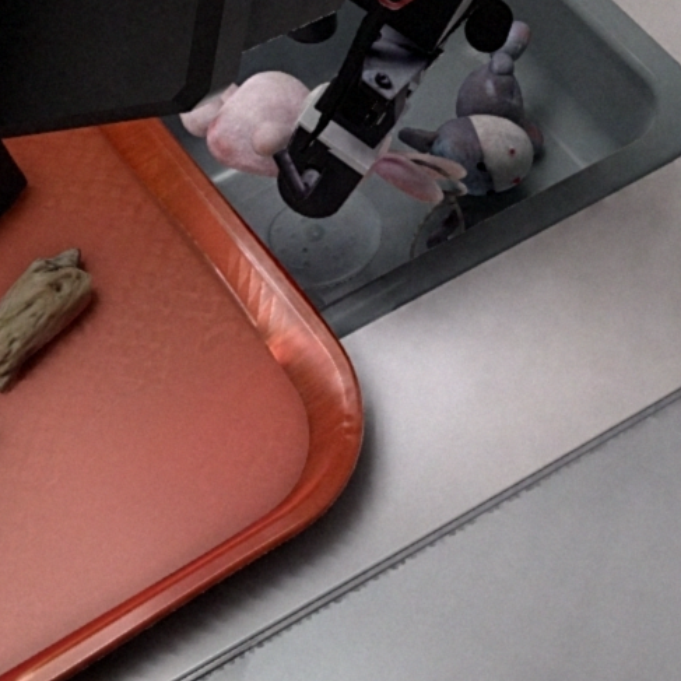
**Question:** Depth reading at the gray plush animal at (494, 139)? Measure in inches. Roughly is fine. Format: JSON
**Answer:** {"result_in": 26}

**Question:** how far away is the surface at (2, 369) from the camera in this shot
Measure in inches. Roughly is fine. Format: JSON
**Answer:** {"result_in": 22}

**Question:** Next, the distance between the gray plush animal at (494, 139) and the surface at (611, 625). Measure in inches. Roughly is fine. Format: JSON
**Answer:** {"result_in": 9}

**Question:** So how far away from us is the surface at (284, 291) in this picture? Measure in inches. Roughly is fine. Format: JSON
**Answer:** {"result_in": 23}

**Question:** Depth estimate for the surface at (547, 483), please. Measure in inches. Roughly is fine. Format: JSON
**Answer:** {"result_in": 22}

